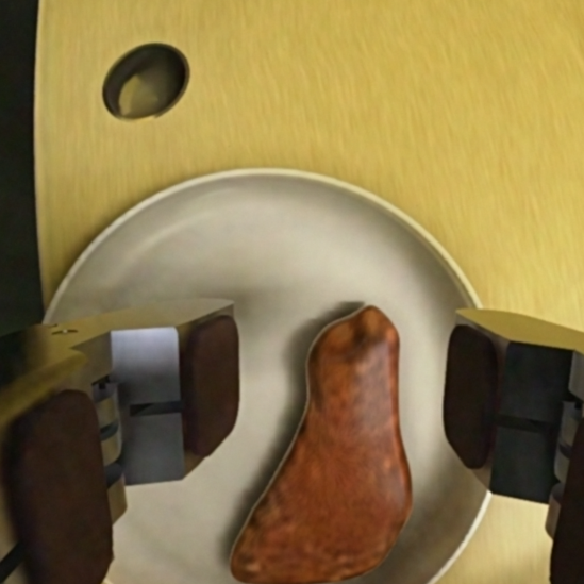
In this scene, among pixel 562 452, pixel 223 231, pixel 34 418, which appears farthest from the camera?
pixel 223 231

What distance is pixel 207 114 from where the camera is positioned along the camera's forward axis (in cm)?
28.7

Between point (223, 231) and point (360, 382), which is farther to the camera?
point (223, 231)

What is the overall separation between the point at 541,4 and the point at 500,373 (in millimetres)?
273

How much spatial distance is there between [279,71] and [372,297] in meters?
0.129

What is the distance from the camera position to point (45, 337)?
9.4cm

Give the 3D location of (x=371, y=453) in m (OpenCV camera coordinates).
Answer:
(0.034, 0.069, 0.233)

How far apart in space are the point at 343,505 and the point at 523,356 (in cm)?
15.5

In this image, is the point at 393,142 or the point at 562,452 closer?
the point at 562,452

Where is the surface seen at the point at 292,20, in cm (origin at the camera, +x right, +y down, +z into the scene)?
(-0.3, -15.0, 29.0)

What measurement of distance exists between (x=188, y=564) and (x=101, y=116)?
9.45 inches

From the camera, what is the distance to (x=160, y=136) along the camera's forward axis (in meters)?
0.288

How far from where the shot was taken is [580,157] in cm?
26.7

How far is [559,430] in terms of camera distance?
98 mm

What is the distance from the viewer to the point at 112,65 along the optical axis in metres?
0.296

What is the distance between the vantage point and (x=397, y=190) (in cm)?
27.3

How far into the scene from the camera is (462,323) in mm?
133
